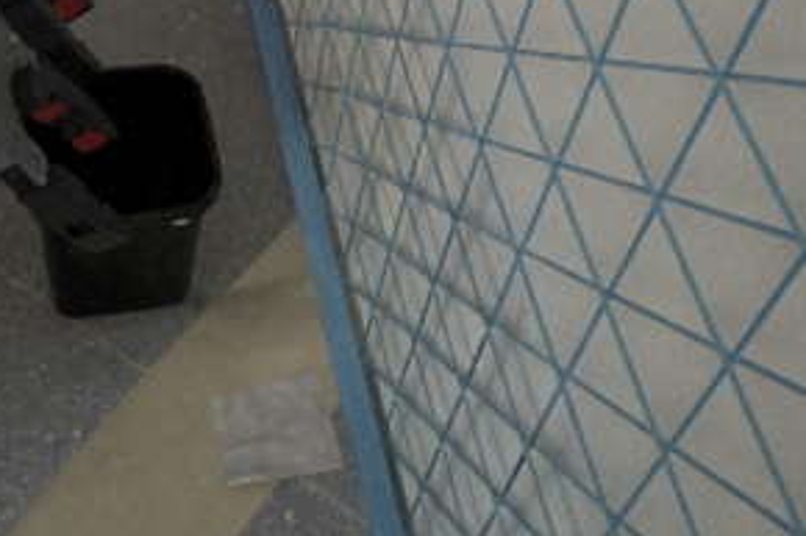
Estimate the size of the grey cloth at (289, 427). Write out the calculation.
Real size ≈ 13.5 cm
Opposite edges: (217, 442), (330, 419)
Apparent size = √((330 − 217)² + (442 − 419)²) = 115 px
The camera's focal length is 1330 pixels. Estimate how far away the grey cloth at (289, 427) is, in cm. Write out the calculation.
Depth = focal length × real size ÷ apparent size = 1330 × 13.5 ÷ 115 = 156.1 cm
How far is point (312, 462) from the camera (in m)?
1.518
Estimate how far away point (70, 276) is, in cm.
151.7
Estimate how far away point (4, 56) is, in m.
1.272
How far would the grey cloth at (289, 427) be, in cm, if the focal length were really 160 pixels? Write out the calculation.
Depth = focal length × real size ÷ apparent size = 160 × 13.5 ÷ 115 = 18.8 cm
